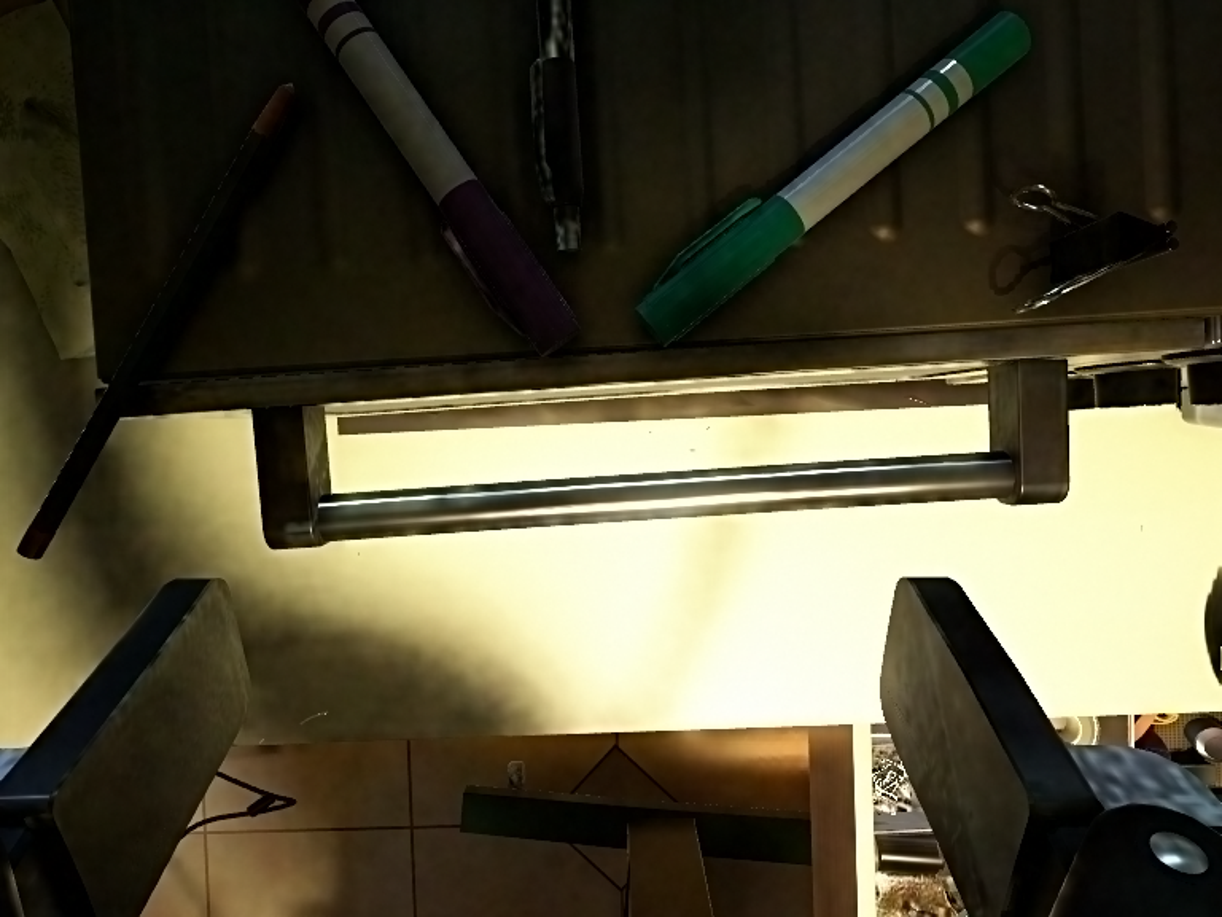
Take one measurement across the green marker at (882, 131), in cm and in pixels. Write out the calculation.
Actual span ≈ 14.1 cm
Opposite edges: (643, 325), (1021, 19)
Span in pixels = √((1021 − 643)² + (325 − 19)²) = 486 px
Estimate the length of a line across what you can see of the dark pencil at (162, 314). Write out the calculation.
Actual span ≈ 16.4 cm
Opposite edges: (27, 556), (292, 83)
Span in pixels = √((292 − 27)² + (556 − 83)²) = 542 px
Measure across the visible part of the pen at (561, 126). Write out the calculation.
Actual span ≈ 1.4 cm
Opposite edges: (533, 128), (578, 125)
Span in pixels = √((578 − 533)² + (128 − 125)²) = 45 px
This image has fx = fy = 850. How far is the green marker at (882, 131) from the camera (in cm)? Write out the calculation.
Distance = focal length × actual span / span in pixels = 850 × 14.1 / 486 = 24.7 cm
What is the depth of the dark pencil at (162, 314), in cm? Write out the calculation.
Distance = focal length × actual span / span in pixels = 850 × 16.4 / 542 = 25.7 cm
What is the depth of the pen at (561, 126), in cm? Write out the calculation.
Distance = focal length × actual span / span in pixels = 850 × 1.4 / 45 = 26.4 cm
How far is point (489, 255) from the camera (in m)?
0.25
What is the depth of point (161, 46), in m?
0.26
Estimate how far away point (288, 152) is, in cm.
26.2
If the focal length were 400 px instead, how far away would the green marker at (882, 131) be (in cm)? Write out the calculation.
Distance = focal length × actual span / span in pixels = 400 × 14.1 / 486 = 11.6 cm
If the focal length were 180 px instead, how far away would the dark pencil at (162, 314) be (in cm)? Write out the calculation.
Distance = focal length × actual span / span in pixels = 180 × 16.4 / 542 = 5.4 cm
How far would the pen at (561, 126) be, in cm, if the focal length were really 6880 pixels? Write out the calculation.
Distance = focal length × actual span / span in pixels = 6880 × 1.4 / 45 = 214.0 cm
